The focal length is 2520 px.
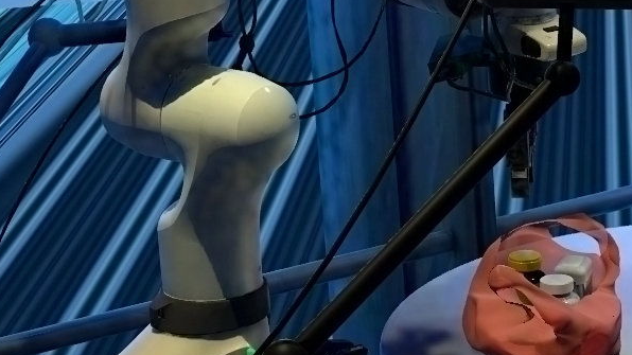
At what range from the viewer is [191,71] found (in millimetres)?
2689

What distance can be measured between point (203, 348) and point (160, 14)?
0.37 m

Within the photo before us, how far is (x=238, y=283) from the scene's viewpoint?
8.946 ft

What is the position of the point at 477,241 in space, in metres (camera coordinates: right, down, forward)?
(0.253, 0.099, 3.943)

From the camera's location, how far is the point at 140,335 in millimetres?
2775

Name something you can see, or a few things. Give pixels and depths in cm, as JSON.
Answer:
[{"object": "salmon-pink bag", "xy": [501, 326], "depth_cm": 296.1}]

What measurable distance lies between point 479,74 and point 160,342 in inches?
49.69

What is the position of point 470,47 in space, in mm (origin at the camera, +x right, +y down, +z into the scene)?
(181, -153, 2951)

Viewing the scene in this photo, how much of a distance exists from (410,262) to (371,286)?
5.870 feet

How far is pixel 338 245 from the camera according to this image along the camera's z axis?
2.28 m

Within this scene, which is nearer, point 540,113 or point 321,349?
point 540,113

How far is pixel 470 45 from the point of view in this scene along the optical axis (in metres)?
2.96

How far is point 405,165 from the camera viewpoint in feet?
13.29

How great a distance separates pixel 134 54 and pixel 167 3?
0.08 m

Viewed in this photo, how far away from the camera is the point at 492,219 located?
394.8cm

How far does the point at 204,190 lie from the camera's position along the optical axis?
267.1 cm

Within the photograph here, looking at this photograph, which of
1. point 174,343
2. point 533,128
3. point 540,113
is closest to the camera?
point 540,113
